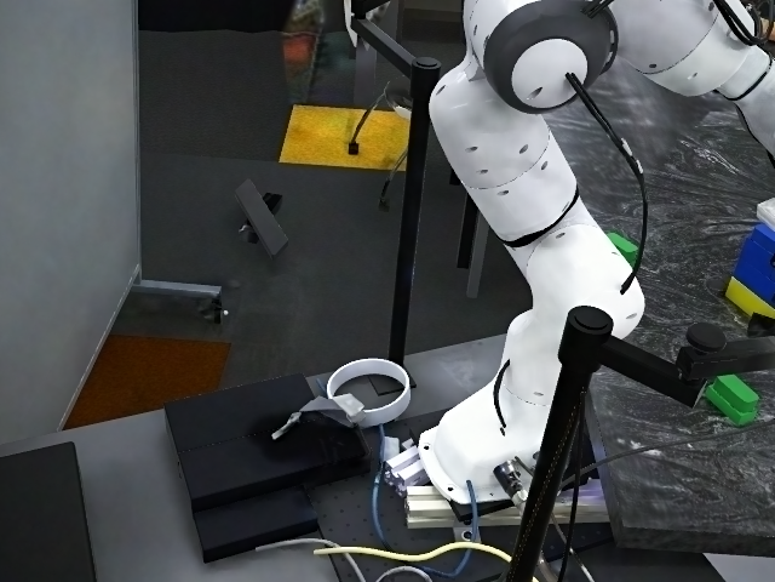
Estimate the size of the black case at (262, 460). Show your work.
Actual size ≈ 26.4 cm
Opposite edges: (182, 483), (362, 432)
Size in pixels = √((362 - 182)² + (483 - 432)²) = 187 px
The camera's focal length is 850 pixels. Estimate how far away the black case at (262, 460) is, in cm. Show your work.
Distance from the camera = focal length × actual size / size in pixels = 850 × 26.4 / 187 = 120.0 cm
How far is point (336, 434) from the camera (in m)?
1.236
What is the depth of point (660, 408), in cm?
115.3
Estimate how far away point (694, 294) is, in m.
1.378
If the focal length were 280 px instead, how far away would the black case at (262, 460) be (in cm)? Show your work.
Distance from the camera = focal length × actual size / size in pixels = 280 × 26.4 / 187 = 39.5 cm
